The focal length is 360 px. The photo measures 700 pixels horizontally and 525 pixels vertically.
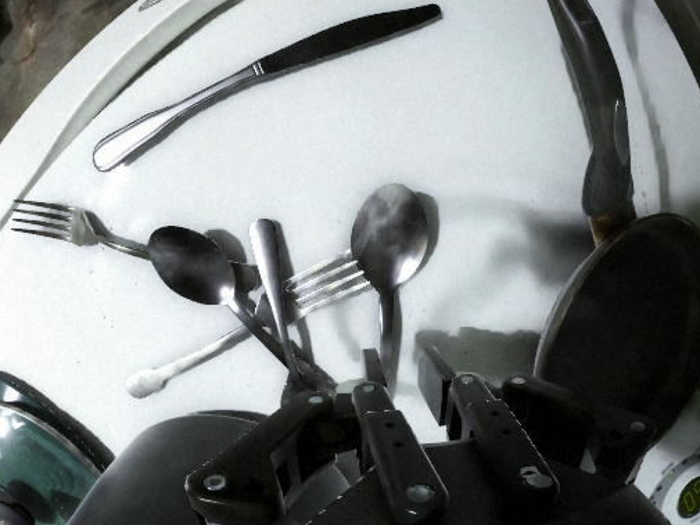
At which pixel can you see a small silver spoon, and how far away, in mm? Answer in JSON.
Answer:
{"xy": [273, 290], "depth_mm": 191}

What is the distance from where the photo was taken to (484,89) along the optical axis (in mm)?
192

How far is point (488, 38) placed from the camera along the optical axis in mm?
186

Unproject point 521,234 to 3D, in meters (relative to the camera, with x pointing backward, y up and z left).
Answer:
(-0.207, 0.017, -0.106)

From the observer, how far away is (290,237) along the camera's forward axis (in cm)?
19.9

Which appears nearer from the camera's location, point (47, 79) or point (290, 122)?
point (290, 122)

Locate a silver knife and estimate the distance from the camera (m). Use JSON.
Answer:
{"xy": [374, 29], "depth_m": 0.177}

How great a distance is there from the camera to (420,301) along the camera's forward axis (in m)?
0.21

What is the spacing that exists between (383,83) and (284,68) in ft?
0.18

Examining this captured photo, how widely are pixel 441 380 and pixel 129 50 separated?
267 millimetres

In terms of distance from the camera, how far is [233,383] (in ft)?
0.69

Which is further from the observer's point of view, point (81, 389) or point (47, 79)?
point (47, 79)

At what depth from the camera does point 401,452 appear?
3.03 inches

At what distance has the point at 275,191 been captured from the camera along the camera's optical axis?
194 millimetres

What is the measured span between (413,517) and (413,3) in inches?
9.44

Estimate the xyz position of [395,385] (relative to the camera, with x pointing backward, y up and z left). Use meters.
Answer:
(-0.217, -0.077, -0.028)

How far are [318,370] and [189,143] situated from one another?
6.02 inches

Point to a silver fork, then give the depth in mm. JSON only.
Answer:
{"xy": [79, 229], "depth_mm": 182}

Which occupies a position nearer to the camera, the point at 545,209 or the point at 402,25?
the point at 402,25

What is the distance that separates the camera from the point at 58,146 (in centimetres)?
19.6
